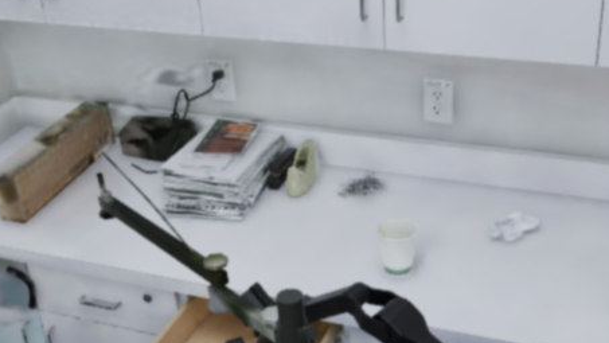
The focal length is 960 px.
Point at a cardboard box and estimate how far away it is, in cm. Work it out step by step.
Pixel: (59, 141)
Edges: (33, 138), (72, 181)
Size in pixels = √((72 - 33)² + (181 - 138)²) = 58 px
Real size ≈ 15.4 cm
Distance = focal length × real size / size in pixels = 960 × 15.4 / 58 = 254.9 cm
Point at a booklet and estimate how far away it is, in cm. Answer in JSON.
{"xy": [222, 136], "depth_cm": 250.1}
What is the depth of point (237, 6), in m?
2.064
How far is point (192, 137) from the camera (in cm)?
263.8
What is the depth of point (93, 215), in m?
2.412
